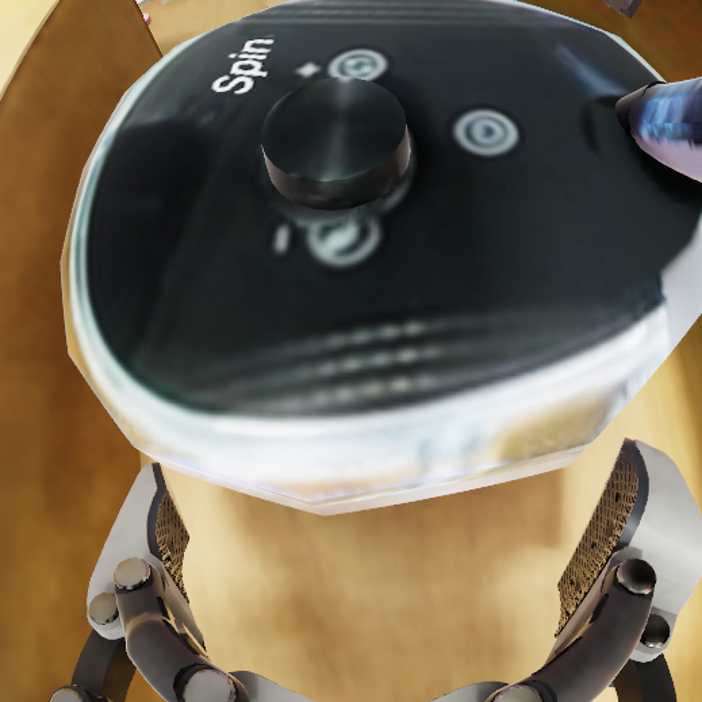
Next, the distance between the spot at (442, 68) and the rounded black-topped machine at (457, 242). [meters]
Roughly 0.045 m.
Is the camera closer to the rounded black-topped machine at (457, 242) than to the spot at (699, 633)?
yes
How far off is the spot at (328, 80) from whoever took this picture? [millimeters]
The spot at (328, 80) sits about 75 mm away.
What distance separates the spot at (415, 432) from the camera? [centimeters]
The depth is 6.6 cm.
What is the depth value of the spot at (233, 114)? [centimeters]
The depth is 8.5 cm.
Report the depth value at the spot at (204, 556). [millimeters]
Looks like 154 mm.
